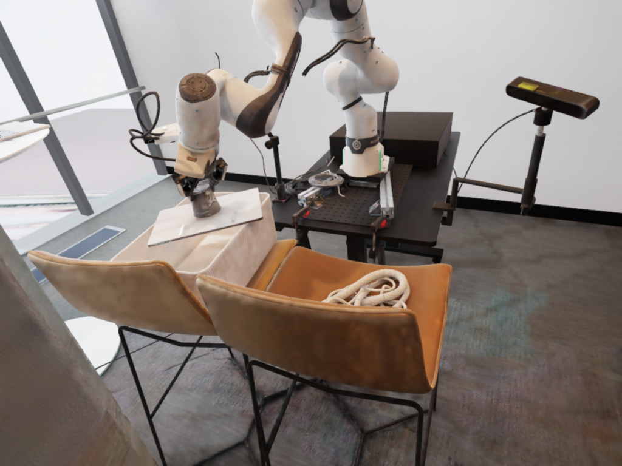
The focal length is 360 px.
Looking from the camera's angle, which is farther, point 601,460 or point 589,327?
point 589,327

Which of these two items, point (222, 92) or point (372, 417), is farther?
point (372, 417)

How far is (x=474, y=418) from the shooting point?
1320mm

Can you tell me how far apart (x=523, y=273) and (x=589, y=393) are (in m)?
0.725

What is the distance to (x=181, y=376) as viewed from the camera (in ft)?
5.301

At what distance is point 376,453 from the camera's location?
49.30 inches

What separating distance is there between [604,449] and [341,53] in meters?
1.550

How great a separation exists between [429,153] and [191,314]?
114.7 centimetres

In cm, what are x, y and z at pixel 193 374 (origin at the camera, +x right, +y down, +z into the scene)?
(-53.5, 64.3, 162.0)

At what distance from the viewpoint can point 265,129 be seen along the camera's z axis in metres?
0.769

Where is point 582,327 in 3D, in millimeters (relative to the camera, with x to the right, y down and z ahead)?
(1229, 428, 1612)

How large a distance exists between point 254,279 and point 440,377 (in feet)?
3.192

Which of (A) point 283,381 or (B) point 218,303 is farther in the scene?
(A) point 283,381

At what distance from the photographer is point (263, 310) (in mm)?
528

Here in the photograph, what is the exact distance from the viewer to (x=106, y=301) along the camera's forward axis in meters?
0.743

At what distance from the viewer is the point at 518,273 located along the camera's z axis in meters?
1.955

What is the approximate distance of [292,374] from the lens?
2.629ft
